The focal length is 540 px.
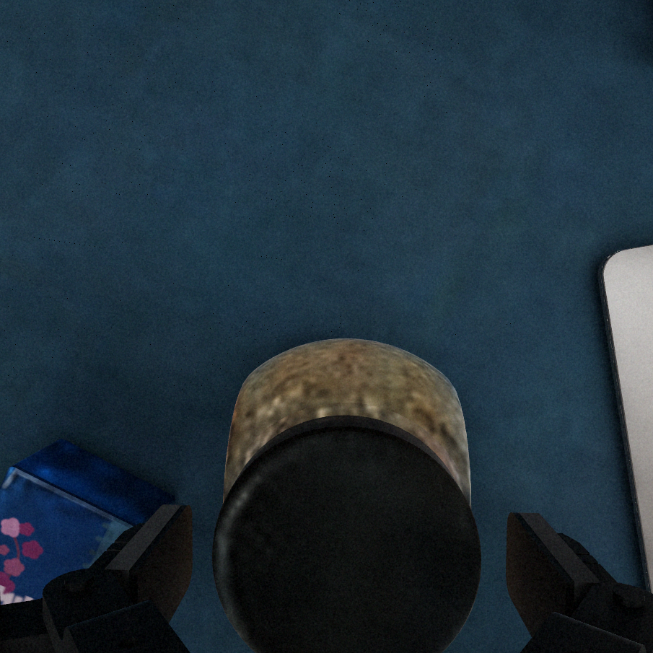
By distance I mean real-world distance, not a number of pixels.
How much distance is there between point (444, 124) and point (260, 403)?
0.444 ft

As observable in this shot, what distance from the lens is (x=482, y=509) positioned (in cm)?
22.3

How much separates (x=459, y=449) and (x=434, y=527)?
2.8 cm

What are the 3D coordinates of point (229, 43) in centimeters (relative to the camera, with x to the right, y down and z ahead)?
(-3.9, -11.3, 21.7)

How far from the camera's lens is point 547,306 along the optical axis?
217 millimetres

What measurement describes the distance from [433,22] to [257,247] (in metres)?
0.11

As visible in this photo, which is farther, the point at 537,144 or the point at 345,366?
the point at 537,144

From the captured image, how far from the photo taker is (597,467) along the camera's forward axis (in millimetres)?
220

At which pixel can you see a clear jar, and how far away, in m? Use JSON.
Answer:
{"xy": [304, 394], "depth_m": 0.151}

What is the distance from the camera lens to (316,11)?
215mm

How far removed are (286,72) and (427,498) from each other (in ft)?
0.56

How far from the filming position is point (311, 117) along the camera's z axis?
217 millimetres

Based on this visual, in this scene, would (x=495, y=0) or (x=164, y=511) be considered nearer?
(x=164, y=511)

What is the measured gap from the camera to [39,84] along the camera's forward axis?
0.22 m

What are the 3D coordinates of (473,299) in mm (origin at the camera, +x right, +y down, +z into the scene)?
(59, -11, 218)

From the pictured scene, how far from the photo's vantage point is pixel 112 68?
0.22 meters

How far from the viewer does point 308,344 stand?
17.6 cm

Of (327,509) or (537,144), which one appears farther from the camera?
(537,144)
